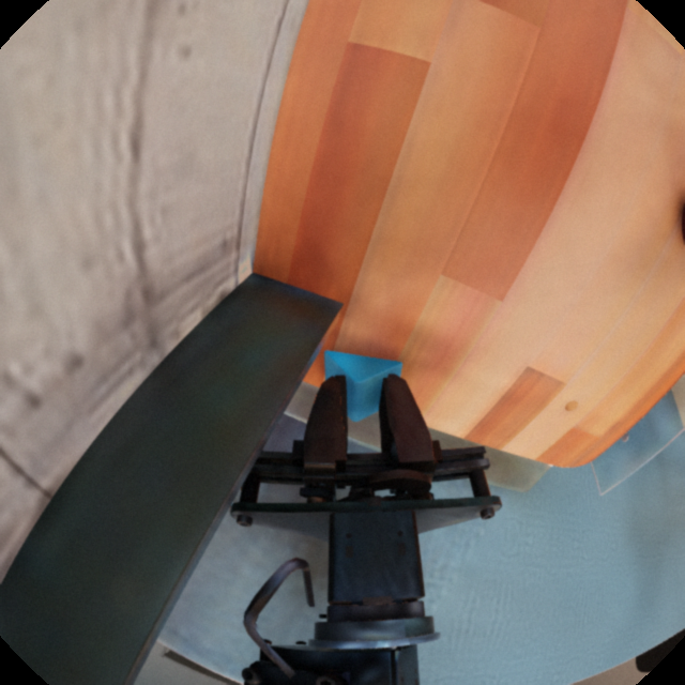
Between the surface at x=293, y=642 and the surface at x=470, y=580, how much farther out is the latter (meters)? No need to be exact.
0.05 metres.
What is the depth value of the surface at x=572, y=167 (meters)? No need to be exact.
0.08 metres.
Find the depth of the surface at x=594, y=213. In meters, please. No need to be exact.
0.08 metres.
For my depth test, please say which of the surface at x=441, y=645 and the surface at x=409, y=29 is the farther object.
The surface at x=441, y=645.
Between the surface at x=293, y=642 and the surface at x=409, y=29, how far is it (meters)? No need to be exact.
0.30 metres.
camera to the surface at x=546, y=400 distance pls
In meters, please. No need to be exact.
0.14 metres.
